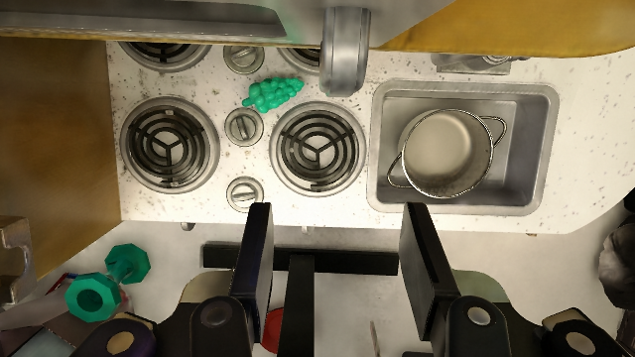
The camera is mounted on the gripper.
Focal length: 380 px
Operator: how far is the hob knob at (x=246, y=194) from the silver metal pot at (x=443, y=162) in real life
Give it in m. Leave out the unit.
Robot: 0.309
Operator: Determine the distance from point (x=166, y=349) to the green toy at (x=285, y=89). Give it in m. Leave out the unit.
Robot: 0.430
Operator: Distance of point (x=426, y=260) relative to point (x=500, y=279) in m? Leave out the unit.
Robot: 1.271
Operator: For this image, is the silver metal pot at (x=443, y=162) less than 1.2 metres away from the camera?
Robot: Yes.
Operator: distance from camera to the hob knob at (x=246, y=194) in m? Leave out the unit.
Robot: 0.518
